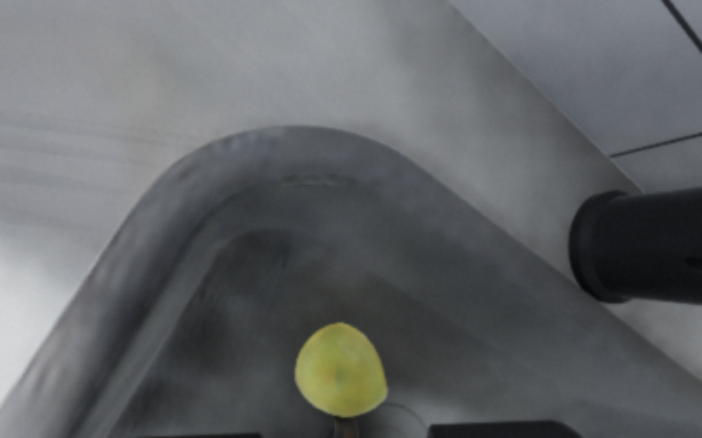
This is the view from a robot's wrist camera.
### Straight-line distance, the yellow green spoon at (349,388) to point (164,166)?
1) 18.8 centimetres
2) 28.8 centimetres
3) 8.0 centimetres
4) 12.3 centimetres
3)

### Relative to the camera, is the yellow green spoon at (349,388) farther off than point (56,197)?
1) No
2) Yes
2)

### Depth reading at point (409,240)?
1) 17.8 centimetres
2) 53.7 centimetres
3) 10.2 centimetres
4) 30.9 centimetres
3)

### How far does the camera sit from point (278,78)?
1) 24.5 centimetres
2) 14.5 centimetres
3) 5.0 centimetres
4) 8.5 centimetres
4)

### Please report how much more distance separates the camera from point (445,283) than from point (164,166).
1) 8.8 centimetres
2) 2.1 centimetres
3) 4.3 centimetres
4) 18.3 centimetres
3)

